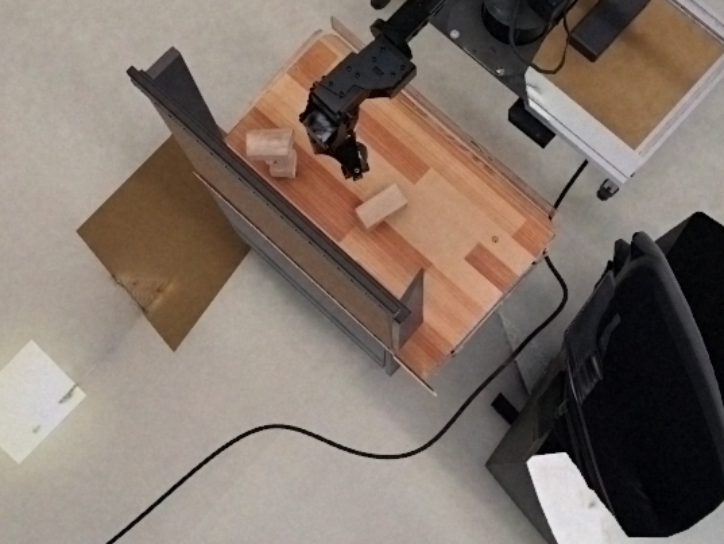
Depth to the black bag located at (649, 397), please. Give it in metres.
I'd say 1.28 meters.
Can you tell me which is farther away, the spot at (362, 60) or the long plain wooden block located at (383, 209)?
The long plain wooden block located at (383, 209) is farther.
Straight-line distance, the spot at (362, 60) to the long plain wooden block located at (383, 209) in metres?
Around 0.38 meters.
Camera-to-spot at (481, 308) range in metres?
1.38 meters, roughly.
What's the distance between the spot at (429, 180) and the spot at (678, 73) in metres?
It's about 0.61 meters.
From the camera's point of view, is the spot at (678, 73) or the spot at (689, 304) farther away?
The spot at (678, 73) is deeper.
